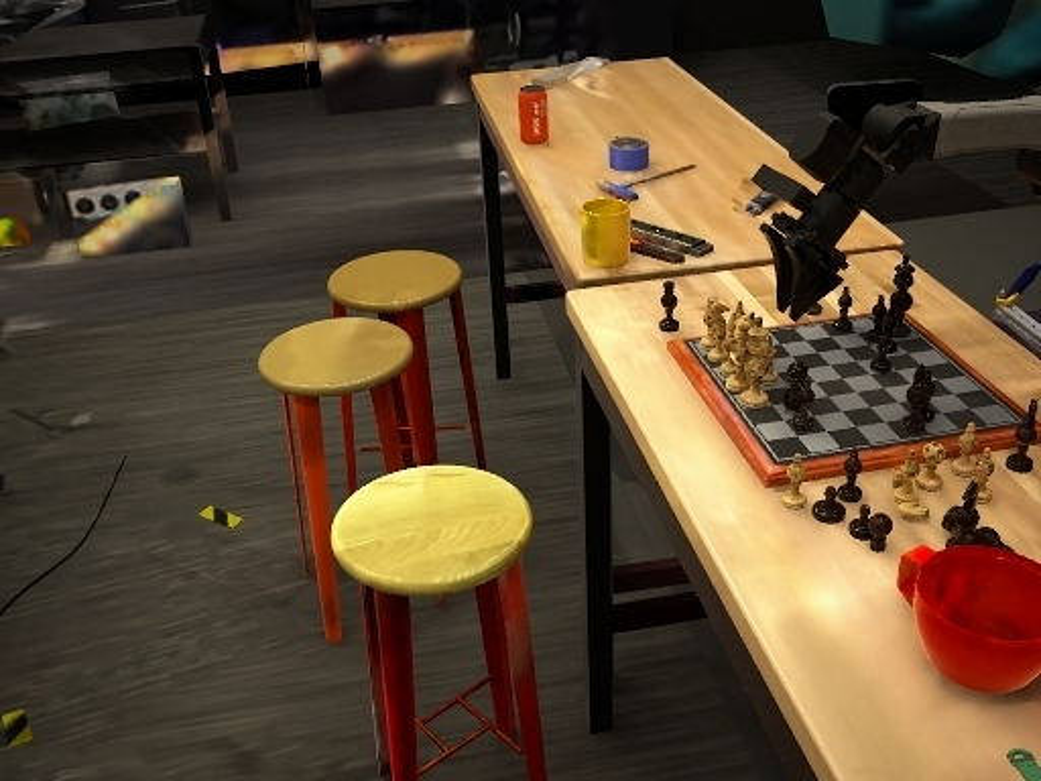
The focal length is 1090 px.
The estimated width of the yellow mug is 0.3 feet.
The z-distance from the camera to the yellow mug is 6.0 feet.
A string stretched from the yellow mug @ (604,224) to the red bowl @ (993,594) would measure 3.2 feet.
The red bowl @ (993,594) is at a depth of 3.5 feet.
